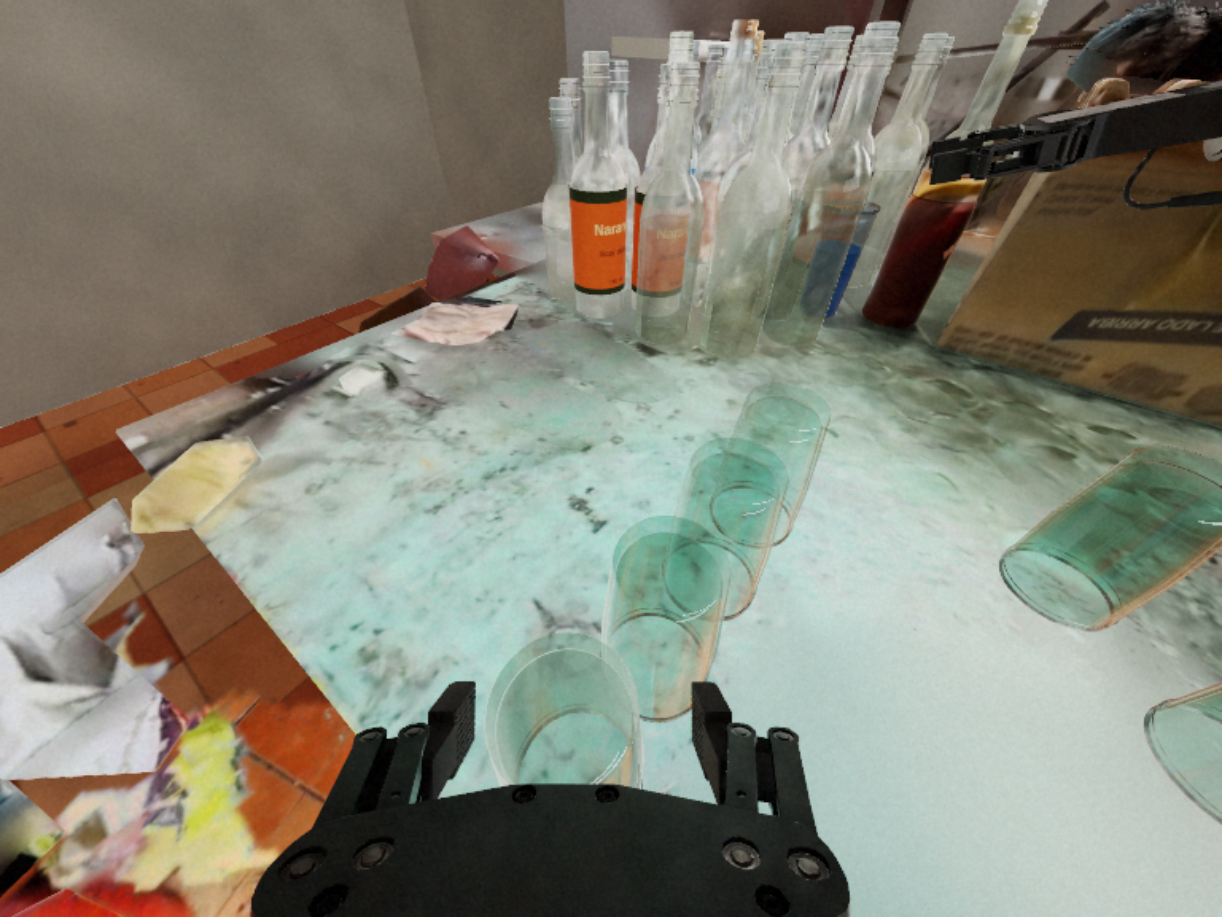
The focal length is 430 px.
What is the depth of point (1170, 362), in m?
0.43
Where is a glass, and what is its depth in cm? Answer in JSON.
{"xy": [1136, 548], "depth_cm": 23.6}
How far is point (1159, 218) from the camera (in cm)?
38.5
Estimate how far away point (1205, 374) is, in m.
0.42
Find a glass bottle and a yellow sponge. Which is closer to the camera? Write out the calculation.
Glass bottle: at (825, 236), depth ~ 46.0 cm
Yellow sponge: at (236, 457), depth ~ 36.2 cm
Comparison: 36.2 < 46.0
Closer to the camera: yellow sponge
